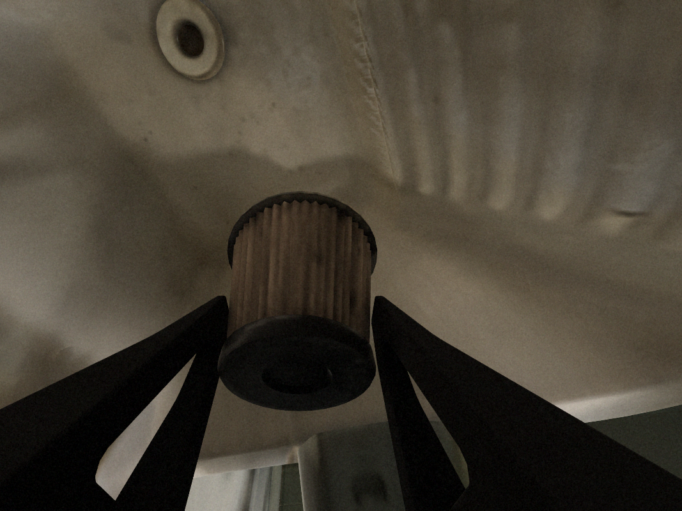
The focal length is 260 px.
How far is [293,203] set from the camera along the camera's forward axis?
0.10 m

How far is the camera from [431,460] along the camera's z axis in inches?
2.91

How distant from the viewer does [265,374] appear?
3.14 inches

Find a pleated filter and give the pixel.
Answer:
(302, 319)

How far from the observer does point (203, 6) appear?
18.8 centimetres

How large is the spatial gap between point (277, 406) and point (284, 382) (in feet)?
0.04

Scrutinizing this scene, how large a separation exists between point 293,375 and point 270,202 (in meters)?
0.07

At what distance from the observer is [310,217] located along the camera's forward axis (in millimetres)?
100

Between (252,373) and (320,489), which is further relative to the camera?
(320,489)

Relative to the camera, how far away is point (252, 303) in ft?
0.25

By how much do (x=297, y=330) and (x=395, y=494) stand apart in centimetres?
10.5

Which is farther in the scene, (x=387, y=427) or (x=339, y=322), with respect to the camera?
(x=387, y=427)

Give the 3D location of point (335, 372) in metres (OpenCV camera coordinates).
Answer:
(-0.003, 0.036, 0.079)

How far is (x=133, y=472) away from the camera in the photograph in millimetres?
63

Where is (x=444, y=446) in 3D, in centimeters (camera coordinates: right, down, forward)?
(4.9, 9.4, 13.4)

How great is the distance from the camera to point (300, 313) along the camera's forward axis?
2.79 inches

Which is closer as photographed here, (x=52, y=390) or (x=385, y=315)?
(x=52, y=390)
